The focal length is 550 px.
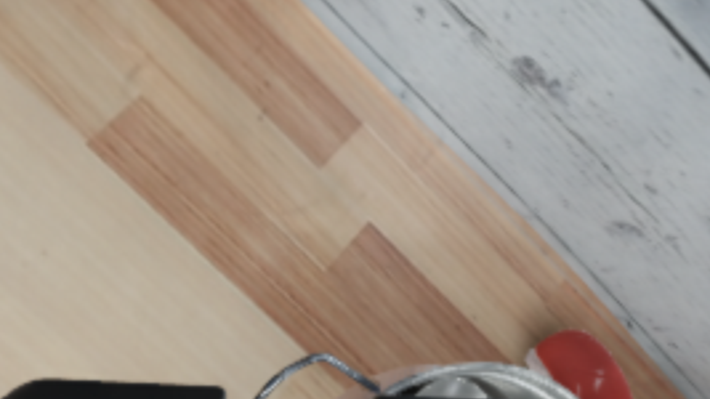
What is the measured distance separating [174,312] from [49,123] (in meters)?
0.087

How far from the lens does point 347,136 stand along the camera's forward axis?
0.801 feet

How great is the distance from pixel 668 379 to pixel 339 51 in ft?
0.734

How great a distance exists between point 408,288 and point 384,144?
0.064 meters

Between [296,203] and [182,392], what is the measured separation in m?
0.186

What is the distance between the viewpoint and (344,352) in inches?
9.09

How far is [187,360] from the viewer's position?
20.9 cm

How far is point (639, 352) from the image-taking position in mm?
281

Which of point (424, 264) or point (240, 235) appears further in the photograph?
point (424, 264)

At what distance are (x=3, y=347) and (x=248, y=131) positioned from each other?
0.125 m

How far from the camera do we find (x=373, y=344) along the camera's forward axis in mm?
236

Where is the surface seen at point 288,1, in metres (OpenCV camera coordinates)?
(-0.030, -0.085, 0.243)

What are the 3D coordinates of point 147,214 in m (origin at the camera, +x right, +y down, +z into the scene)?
(-0.083, 0.006, 0.211)

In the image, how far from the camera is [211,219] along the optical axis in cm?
21.9

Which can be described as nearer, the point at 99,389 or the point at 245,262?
the point at 99,389

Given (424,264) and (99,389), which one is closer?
(99,389)

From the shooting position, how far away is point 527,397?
159mm

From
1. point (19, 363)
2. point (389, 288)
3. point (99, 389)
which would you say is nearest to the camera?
point (99, 389)

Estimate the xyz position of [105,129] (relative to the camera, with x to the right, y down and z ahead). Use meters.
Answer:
(-0.099, -0.028, 0.210)

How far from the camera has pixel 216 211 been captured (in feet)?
0.724

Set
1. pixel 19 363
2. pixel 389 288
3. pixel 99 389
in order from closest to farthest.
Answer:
1. pixel 99 389
2. pixel 19 363
3. pixel 389 288

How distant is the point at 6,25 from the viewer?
203 millimetres

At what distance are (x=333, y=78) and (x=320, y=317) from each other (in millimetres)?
104
